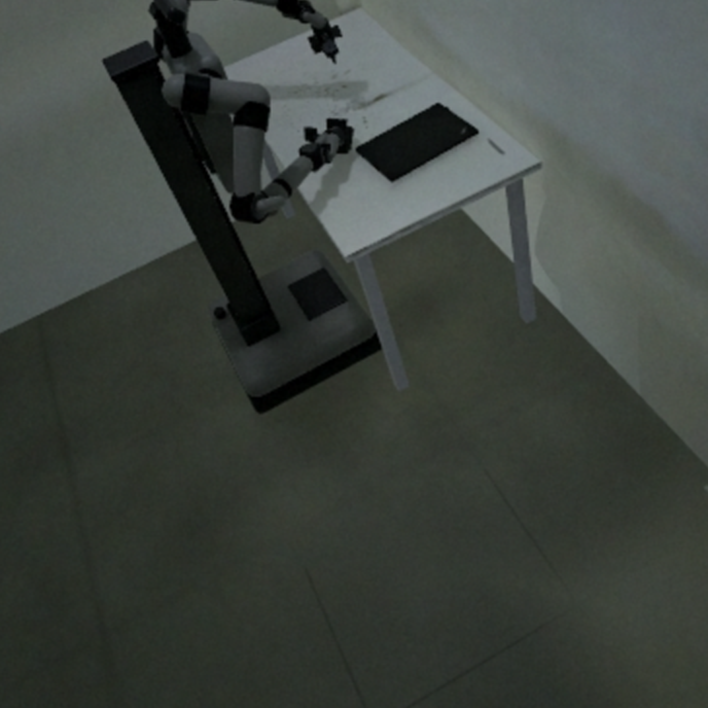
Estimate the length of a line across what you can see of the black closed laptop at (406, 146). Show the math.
True size ≈ 30.8 cm
Endpoints: (373, 165), (460, 117)
Apparent size = √((460 − 373)² + (165 − 117)²) = 99 px
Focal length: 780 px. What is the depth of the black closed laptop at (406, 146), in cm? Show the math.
Distance = focal length × true size / apparent size = 780 × 30.8 / 99 = 242.7 cm
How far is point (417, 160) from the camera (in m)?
2.250
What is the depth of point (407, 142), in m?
2.317
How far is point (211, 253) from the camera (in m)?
2.339
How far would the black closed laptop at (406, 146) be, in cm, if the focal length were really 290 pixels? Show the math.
Distance = focal length × true size / apparent size = 290 × 30.8 / 99 = 90.2 cm
